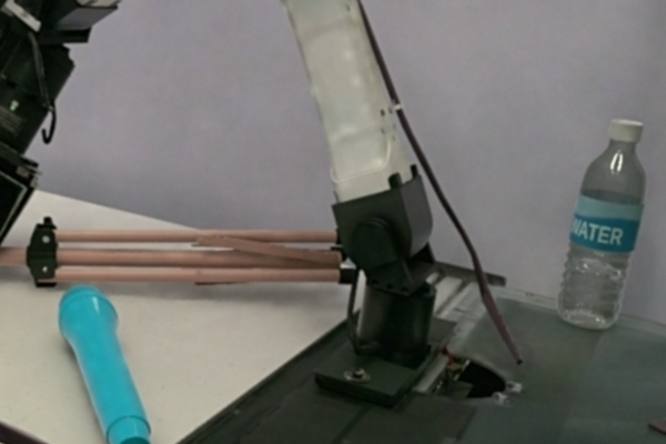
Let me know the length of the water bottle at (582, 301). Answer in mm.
211
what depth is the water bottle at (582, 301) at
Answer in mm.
908
